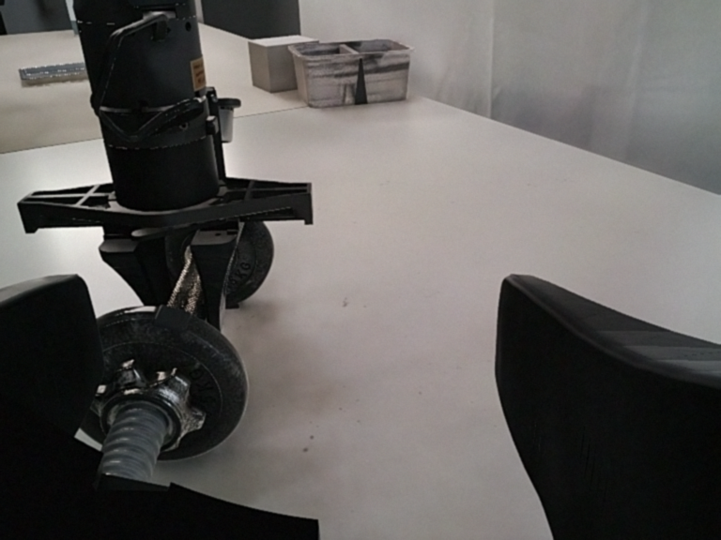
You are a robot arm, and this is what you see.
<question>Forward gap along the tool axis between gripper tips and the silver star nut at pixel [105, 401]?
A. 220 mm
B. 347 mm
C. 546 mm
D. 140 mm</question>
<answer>D.</answer>
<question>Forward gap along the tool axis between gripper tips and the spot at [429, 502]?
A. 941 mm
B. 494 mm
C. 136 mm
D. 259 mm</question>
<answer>C.</answer>
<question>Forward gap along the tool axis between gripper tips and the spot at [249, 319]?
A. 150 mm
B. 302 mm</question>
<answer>B.</answer>
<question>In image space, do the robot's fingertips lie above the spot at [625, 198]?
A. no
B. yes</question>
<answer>A.</answer>
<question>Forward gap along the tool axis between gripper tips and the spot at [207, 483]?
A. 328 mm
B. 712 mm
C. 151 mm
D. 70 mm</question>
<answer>C.</answer>
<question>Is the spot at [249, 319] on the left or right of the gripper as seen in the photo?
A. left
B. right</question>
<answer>A.</answer>
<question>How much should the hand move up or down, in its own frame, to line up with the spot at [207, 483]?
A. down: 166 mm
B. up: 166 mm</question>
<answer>A.</answer>
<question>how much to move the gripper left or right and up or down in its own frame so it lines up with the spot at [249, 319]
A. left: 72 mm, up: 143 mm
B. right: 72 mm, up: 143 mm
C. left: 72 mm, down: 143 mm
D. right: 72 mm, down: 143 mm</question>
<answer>C.</answer>
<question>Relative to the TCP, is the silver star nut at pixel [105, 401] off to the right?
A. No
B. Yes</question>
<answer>A.</answer>
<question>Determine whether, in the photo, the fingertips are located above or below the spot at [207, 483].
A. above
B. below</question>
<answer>A.</answer>
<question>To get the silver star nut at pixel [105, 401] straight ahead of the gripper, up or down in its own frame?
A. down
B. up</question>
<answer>A.</answer>
